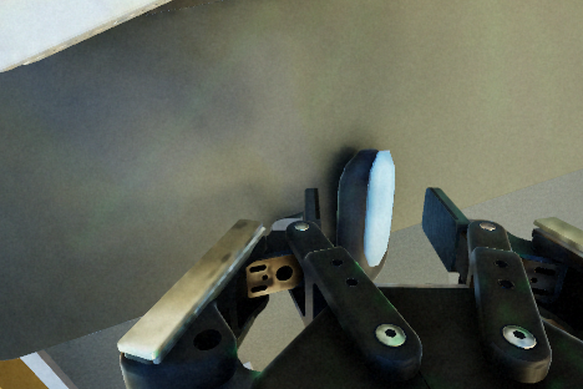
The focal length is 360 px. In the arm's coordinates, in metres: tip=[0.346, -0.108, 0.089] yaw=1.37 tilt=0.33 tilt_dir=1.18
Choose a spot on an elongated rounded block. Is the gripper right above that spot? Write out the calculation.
Elongated rounded block: pixel (359, 187)
Where the gripper would land: (348, 181)
Gap right in the image ≈ 0.005 m
Gap up in the image ≈ -0.002 m
Image right, in the arm's axes = (cos(yaw), sin(yaw)) = (cos(1.37), sin(1.37)) = (0.199, 0.980)
Image up, in the arm's axes = (-sin(yaw), cos(yaw)) = (-0.980, 0.199)
Move = gap right × image right + gap up × image up = 0.005 × (0.199, 0.980) + (-0.002) × (-0.980, 0.199) = (0.003, 0.005) m
Target = tip + move = (0.346, -0.108) + (0.003, 0.005) = (0.349, -0.103) m
Length of the move = √(0.003² + 0.005²) = 0.006 m
Lined up (within 0.02 m)? 0.006 < 0.02, so yes
